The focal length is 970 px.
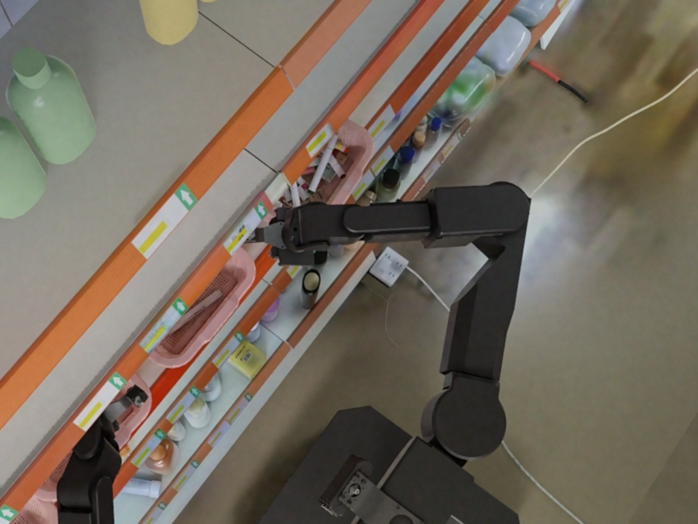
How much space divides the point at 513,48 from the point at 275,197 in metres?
1.63

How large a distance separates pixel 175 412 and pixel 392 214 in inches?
33.49

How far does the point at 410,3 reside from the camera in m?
1.68

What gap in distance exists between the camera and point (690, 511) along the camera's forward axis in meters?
2.85

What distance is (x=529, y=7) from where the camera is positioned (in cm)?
303.5

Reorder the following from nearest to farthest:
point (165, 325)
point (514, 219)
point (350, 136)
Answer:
point (165, 325)
point (514, 219)
point (350, 136)

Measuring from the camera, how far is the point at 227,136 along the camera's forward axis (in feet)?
3.88

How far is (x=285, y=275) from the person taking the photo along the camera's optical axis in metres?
2.29

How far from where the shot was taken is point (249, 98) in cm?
119.3

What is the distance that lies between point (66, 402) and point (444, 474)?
1.924 ft

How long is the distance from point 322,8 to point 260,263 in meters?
0.74

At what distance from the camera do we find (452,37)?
2.09 meters

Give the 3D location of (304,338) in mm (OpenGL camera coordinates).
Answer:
(-131, -223, -2836)

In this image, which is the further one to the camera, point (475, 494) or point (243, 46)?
point (475, 494)

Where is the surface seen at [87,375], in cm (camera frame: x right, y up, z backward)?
(-39.4, -17.1, -146.0)

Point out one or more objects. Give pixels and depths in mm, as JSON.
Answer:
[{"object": "pink basket", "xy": [245, 279], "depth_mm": 1809}, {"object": "white tube", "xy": [144, 486], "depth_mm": 2599}, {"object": "black bottle", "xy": [312, 276], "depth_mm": 2629}, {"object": "white marker", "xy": [323, 160], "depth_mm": 1903}]

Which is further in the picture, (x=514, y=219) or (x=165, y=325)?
(x=514, y=219)

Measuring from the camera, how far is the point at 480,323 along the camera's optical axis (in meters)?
1.59
